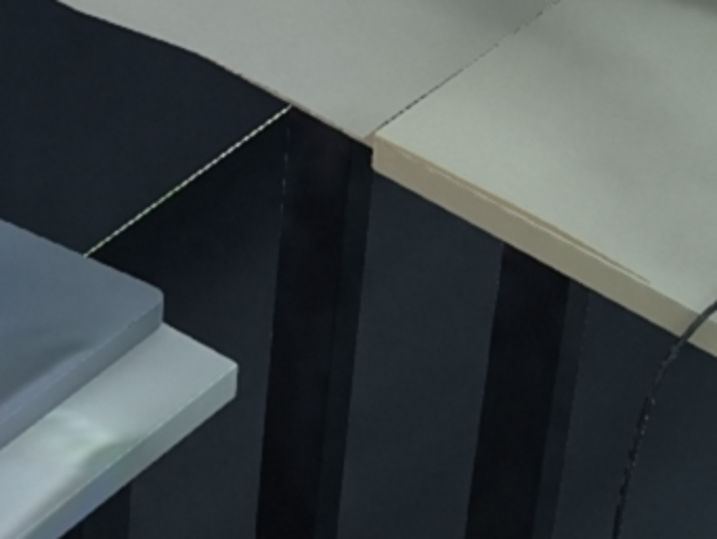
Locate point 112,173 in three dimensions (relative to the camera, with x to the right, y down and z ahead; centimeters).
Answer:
(-18.8, -7.4, 271.1)

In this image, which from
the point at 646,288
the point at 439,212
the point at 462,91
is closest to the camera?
the point at 646,288

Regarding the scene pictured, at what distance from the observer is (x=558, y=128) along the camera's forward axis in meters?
1.686

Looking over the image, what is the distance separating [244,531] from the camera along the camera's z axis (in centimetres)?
250.6

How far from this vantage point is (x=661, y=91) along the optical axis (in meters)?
1.717

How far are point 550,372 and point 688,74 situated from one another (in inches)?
6.33

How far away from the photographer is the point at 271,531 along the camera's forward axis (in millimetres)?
1962

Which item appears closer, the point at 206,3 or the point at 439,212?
the point at 206,3

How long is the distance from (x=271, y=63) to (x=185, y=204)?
1.091 metres

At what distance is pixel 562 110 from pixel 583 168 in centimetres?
4.6

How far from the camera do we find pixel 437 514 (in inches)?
99.82

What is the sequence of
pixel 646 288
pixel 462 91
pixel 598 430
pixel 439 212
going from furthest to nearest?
pixel 439 212 > pixel 598 430 > pixel 462 91 > pixel 646 288

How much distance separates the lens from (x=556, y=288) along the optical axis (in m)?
1.711

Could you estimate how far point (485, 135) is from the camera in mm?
1678

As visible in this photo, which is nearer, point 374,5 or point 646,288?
point 646,288

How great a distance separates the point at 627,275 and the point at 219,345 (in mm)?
1085

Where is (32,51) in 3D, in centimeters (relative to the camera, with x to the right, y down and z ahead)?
(-23.4, -15.6, 254.2)

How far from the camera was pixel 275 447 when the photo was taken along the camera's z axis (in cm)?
192.4

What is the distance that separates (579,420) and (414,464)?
0.138 m

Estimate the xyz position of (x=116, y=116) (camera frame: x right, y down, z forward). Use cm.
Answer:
(-18.3, -11.6, 267.9)

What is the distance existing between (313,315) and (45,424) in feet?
0.741

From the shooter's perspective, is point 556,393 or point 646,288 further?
point 556,393

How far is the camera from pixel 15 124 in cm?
256.6
